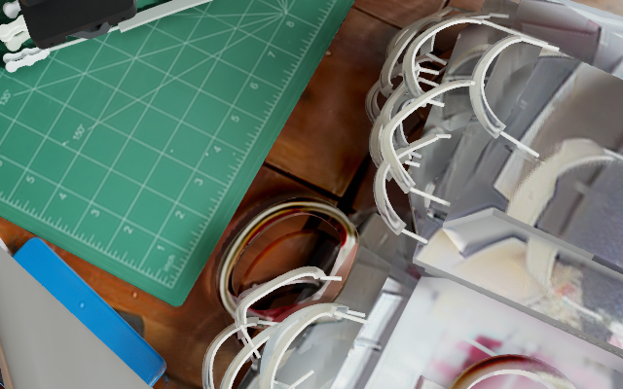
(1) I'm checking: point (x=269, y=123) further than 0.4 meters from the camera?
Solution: Yes.
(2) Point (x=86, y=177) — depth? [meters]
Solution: 0.980
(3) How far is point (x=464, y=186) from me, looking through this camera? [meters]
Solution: 0.887
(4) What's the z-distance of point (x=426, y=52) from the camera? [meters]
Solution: 0.931
